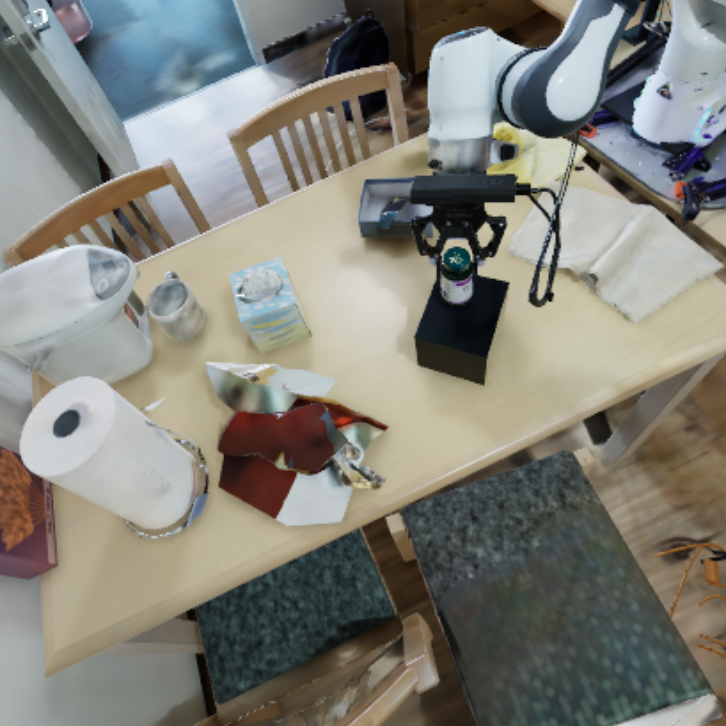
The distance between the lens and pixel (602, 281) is 97.9 cm.
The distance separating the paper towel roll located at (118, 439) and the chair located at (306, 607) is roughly 59.8 cm.
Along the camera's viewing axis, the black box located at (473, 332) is 87.8 cm out.
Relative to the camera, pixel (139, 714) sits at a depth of 111.1 cm.
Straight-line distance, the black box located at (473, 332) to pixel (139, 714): 99.9 cm.
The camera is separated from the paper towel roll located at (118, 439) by 70.0 cm.
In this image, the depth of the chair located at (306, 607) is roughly 111.5 cm.
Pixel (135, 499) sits 79.1 cm from the camera.
